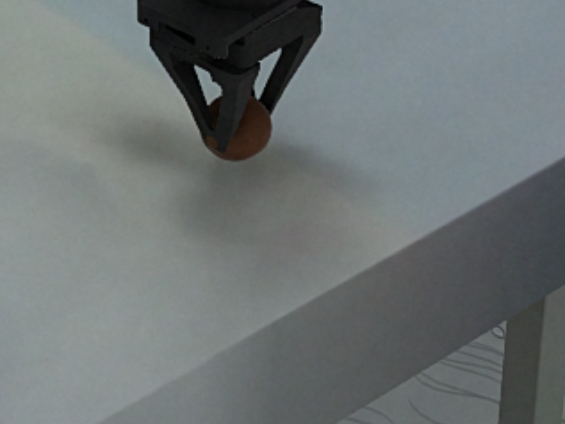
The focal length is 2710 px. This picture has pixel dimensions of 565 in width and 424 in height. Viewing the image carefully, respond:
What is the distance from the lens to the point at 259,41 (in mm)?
1496

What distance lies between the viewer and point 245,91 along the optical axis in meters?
1.513

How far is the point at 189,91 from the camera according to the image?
154.2 cm

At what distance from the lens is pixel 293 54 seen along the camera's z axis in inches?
60.62

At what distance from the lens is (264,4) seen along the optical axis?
4.913 feet

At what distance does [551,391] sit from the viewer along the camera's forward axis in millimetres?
1835
